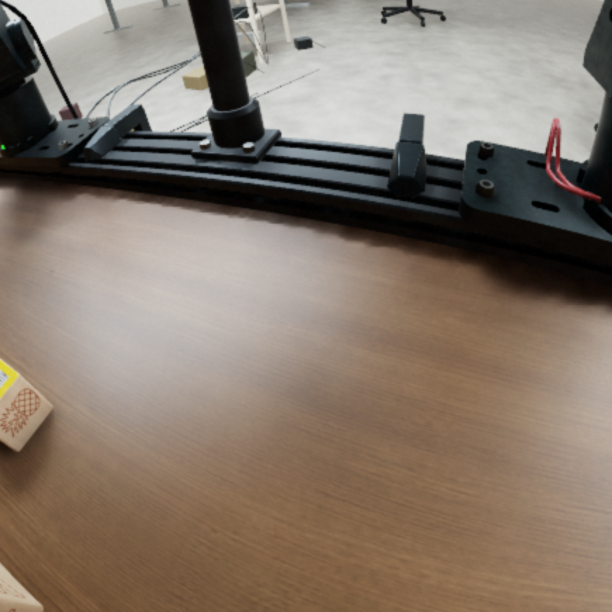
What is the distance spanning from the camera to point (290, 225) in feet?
0.78

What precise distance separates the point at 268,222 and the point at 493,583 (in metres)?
0.21

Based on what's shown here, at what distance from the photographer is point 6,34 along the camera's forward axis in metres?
0.23

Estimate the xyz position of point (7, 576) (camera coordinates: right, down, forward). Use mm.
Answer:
(-95, 98, 97)

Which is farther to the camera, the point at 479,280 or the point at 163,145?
the point at 163,145

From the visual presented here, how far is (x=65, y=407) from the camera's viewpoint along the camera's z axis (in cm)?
16.9

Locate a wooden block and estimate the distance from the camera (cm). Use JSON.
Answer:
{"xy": [11, 394], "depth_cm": 14.4}

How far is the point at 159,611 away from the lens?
4.48 inches

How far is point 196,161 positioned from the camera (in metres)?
0.26

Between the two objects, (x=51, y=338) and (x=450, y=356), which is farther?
(x=51, y=338)

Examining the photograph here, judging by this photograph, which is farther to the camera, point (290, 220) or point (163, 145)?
point (163, 145)

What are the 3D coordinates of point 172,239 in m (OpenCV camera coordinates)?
(-0.081, -0.040, 0.241)

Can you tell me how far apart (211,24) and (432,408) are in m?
0.23

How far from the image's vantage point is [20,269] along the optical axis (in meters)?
0.24

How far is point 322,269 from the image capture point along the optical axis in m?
0.21

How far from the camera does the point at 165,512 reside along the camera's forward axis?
0.455ft

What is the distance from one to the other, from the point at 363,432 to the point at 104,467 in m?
0.11

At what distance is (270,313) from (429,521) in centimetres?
11.7
